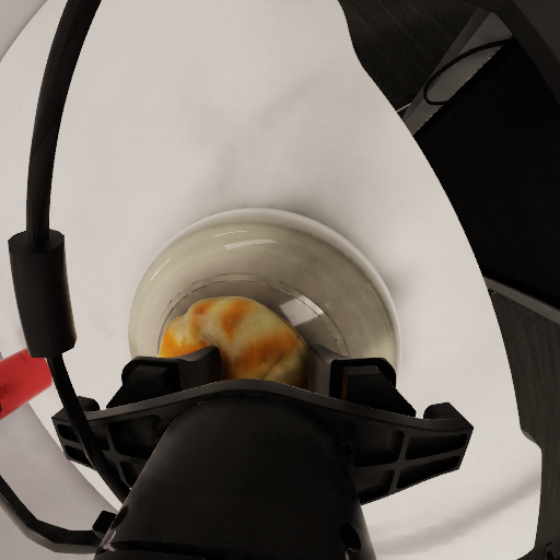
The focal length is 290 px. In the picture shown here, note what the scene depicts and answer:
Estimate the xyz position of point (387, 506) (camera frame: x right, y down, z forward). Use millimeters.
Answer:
(113, 238, 226)

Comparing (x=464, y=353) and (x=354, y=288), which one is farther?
(x=464, y=353)

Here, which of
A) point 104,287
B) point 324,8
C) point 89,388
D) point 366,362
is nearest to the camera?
point 366,362

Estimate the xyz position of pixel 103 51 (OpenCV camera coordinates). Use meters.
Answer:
(-0.167, -0.215, 0.178)

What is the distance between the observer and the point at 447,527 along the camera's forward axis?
0.224m

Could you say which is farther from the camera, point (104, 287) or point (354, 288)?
point (104, 287)

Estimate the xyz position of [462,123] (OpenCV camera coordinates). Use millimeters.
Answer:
(293, -253, 358)

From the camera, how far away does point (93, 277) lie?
223 millimetres

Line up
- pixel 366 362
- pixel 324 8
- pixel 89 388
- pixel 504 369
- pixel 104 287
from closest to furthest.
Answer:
pixel 366 362 < pixel 324 8 < pixel 504 369 < pixel 104 287 < pixel 89 388

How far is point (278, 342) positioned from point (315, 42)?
7.89 inches

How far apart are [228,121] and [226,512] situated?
0.206 m

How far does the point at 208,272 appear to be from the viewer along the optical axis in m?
0.166

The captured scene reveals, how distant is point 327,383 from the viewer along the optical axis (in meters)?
0.101

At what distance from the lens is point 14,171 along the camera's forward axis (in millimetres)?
221

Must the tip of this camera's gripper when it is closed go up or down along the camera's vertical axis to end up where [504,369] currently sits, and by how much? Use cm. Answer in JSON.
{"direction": "down", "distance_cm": 2.4}

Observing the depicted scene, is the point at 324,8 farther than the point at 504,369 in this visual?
No

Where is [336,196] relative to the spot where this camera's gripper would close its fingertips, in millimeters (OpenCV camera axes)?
(44, -101, 14)

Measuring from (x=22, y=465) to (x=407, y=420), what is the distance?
1.590 ft

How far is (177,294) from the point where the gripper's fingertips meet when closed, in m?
0.067

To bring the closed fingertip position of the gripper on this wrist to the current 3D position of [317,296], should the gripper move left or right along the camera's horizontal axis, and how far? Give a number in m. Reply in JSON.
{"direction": "right", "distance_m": 0.029}

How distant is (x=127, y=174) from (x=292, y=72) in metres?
0.146

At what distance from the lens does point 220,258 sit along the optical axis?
6.45 inches

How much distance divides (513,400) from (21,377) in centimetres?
48.6

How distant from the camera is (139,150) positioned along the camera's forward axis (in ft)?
0.632

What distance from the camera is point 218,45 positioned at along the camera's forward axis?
0.545ft

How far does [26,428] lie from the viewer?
275 millimetres

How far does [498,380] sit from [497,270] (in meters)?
0.458
